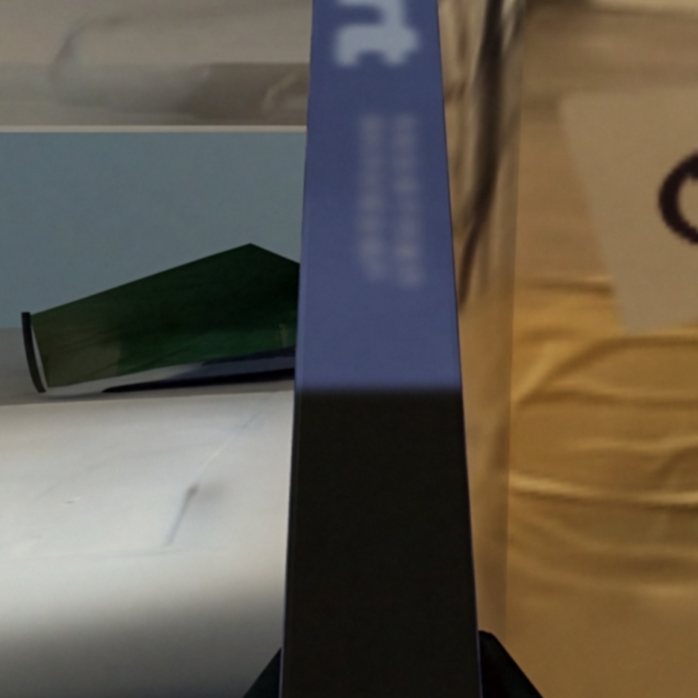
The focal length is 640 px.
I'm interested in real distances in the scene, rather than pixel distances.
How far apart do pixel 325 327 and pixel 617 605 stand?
0.117m

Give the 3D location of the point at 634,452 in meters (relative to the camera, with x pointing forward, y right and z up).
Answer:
(0.147, 0.068, -0.025)

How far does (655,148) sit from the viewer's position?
13.8 cm

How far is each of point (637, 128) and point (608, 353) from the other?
0.050 meters

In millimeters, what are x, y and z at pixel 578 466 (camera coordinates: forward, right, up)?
(146, 54, -28)

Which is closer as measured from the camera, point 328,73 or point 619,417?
point 328,73

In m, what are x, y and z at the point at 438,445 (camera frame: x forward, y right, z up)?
(0.078, 0.011, -0.012)

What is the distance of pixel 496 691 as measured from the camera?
0.072 metres

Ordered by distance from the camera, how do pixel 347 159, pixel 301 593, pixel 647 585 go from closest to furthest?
1. pixel 301 593
2. pixel 347 159
3. pixel 647 585

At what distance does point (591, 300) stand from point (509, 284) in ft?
0.062

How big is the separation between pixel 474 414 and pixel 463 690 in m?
0.112

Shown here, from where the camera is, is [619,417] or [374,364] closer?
[374,364]

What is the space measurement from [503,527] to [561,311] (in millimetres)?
53

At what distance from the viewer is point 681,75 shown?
136 millimetres

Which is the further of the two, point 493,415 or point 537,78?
point 493,415

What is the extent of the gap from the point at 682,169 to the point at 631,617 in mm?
108

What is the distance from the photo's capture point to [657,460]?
0.147 metres

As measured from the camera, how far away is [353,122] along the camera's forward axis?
101mm

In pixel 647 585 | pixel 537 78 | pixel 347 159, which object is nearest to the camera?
pixel 347 159

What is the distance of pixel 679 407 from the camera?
0.146 meters

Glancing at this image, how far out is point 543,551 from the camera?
14.8 centimetres

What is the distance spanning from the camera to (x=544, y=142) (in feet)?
0.441

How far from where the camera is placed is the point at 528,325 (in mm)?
139
